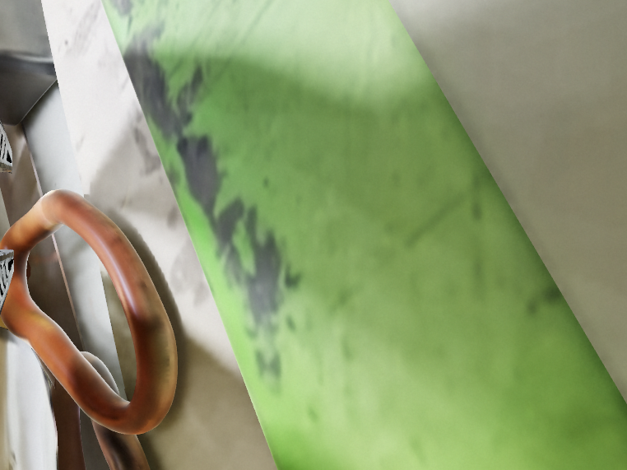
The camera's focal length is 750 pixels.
At what distance from the camera does the brown handled scissors at 79,371 appear? ~193 mm.
How much further away from here is the surface at 60,311 than the surface at 25,316? ~37 mm.
distance the brown handled scissors at 79,371 and the surface at 25,316 ~31 mm.
Depth of the surface at 181,465 from the viewer? ~179 mm.
